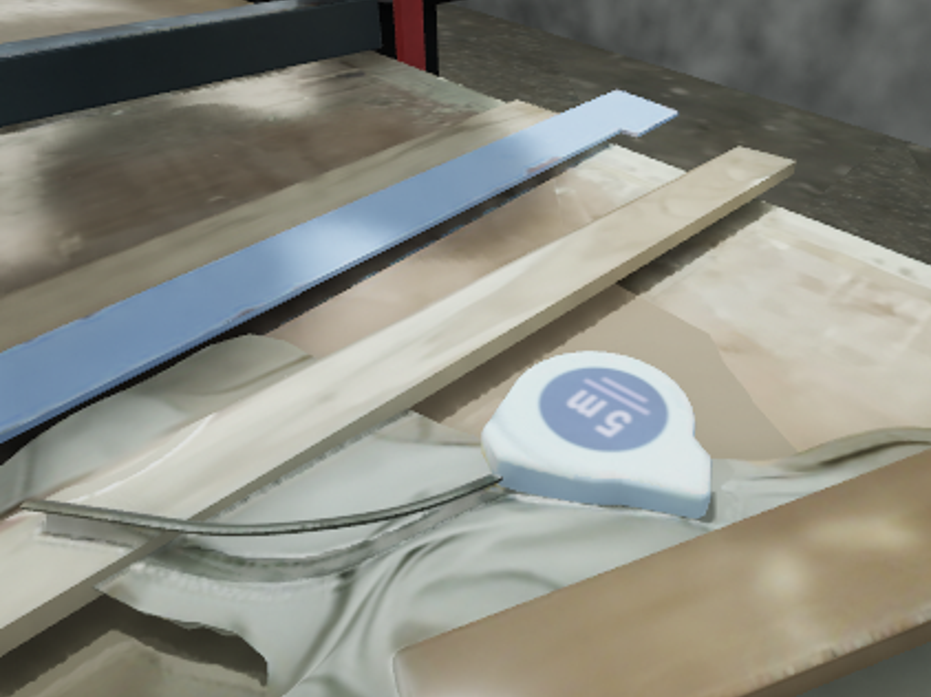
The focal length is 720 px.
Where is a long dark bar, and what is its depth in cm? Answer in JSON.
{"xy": [320, 20], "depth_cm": 50.4}
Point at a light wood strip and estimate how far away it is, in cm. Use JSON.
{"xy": [303, 398], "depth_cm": 22.6}
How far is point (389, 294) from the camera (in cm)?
29.6
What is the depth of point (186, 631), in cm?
17.8
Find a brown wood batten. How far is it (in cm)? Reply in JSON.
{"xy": [929, 512], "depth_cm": 16.6}
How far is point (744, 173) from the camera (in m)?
0.38
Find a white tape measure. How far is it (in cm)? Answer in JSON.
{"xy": [640, 426], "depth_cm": 19.7}
